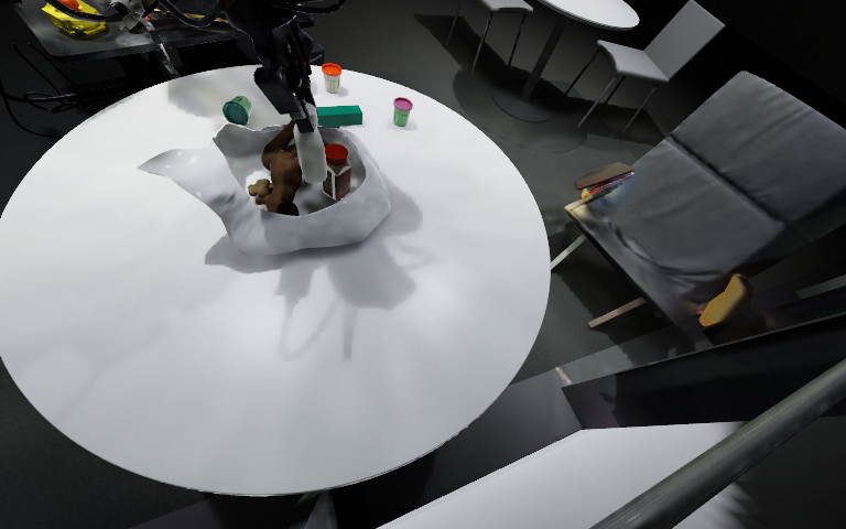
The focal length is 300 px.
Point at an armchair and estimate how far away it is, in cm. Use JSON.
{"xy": [661, 239], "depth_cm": 140.8}
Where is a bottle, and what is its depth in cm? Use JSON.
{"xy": [310, 158], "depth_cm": 45.7}
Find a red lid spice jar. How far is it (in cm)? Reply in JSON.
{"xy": [342, 177], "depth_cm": 57.9}
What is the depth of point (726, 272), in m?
1.275
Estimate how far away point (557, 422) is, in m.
1.218
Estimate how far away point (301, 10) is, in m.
0.299
